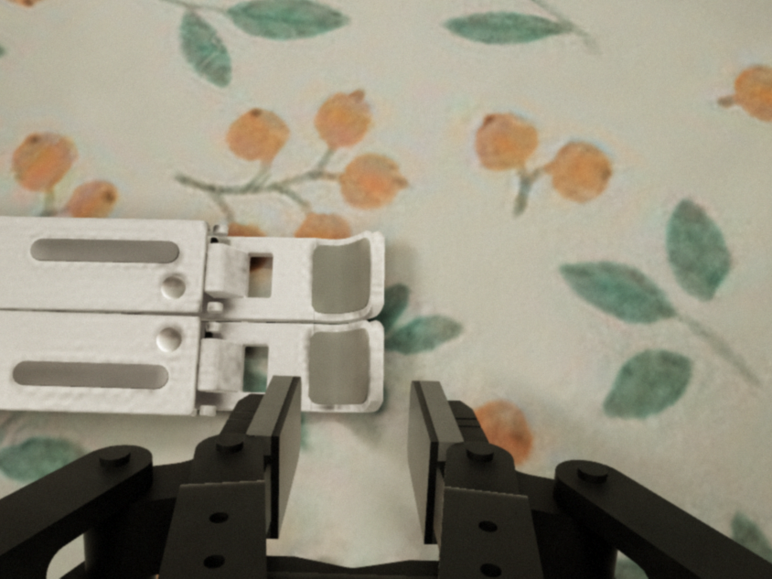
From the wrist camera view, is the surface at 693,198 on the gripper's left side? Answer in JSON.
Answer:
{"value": false}
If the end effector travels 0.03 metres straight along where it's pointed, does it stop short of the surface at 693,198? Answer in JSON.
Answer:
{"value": true}
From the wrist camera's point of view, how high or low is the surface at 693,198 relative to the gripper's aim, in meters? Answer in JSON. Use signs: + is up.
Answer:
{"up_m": 0.050}
